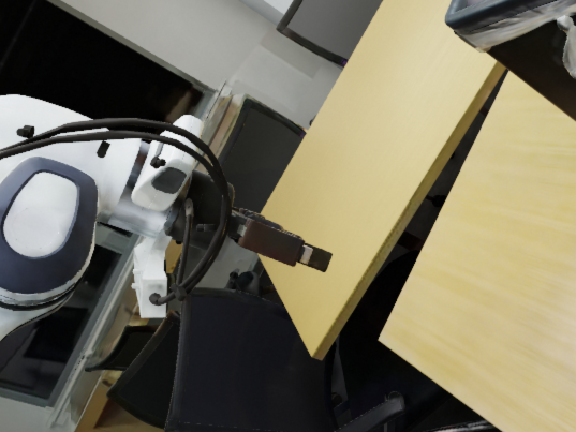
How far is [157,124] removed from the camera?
1.154 feet

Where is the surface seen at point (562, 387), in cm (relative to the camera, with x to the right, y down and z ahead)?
(36.0, 22.5, 68.3)

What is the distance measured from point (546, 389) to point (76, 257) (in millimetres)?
620

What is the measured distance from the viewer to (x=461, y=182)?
1.019 metres

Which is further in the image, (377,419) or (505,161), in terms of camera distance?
(377,419)

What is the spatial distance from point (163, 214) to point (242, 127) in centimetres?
141.2

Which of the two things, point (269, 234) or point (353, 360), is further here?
point (353, 360)

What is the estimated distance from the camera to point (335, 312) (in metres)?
1.200

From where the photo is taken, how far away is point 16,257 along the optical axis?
398 millimetres

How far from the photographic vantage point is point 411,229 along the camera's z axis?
2.301m

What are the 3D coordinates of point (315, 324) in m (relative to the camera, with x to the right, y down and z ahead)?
(0.067, 0.259, 1.250)

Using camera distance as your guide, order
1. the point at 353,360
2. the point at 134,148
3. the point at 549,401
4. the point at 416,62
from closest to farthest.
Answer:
1. the point at 134,148
2. the point at 549,401
3. the point at 416,62
4. the point at 353,360

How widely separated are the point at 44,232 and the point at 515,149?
80.8 cm

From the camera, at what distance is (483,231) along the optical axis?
91.8 centimetres

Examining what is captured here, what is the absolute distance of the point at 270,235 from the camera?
48.8 cm

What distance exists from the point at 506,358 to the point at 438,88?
683 mm

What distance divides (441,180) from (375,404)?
1201mm

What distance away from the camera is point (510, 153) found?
0.941 metres

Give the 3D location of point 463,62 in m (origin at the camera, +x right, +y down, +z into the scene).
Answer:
(0.400, -0.349, 1.175)

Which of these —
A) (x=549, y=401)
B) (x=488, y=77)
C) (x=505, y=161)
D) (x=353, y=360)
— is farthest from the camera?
(x=353, y=360)

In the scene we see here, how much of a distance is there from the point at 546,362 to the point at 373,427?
0.521m

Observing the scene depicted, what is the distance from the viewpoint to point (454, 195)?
1.022 metres
